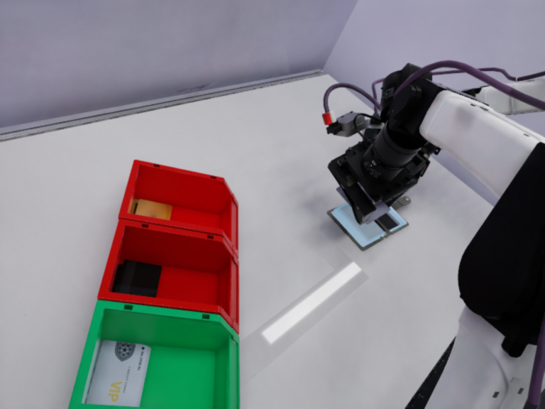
**Question:** The green plastic bin @ (206, 355) and the red plastic bin @ (201, 269): distance? No need to be exact.
**Answer:** Approx. 5 inches

**Question:** Depth-wise, how much farther is point (331, 2) than point (103, 401)? No need to be exact.
**Answer:** Approx. 25 inches

**Question:** Report the depth value at the green plastic bin @ (206, 355). No need to be exact.
**Answer:** Approx. 21 inches

**Question:** depth of the red plastic bin @ (201, 269)
No need to be exact.
**Answer:** Approx. 24 inches

**Question:** Depth-wise, point (393, 346) or point (449, 214): which comes first?
**Answer:** Point (393, 346)

**Question:** In this photo, does point (176, 361) lie less than 50 inches from the point the shot was taken from?
**Answer:** Yes

**Question:** Tell me the distance between point (438, 30) and point (331, 2). No need to be exact.
**Answer:** Approx. 11 inches

**Question:** Tell me the distance from the viewpoint to point (438, 30). No need to be exact.
**Answer:** Approx. 41 inches

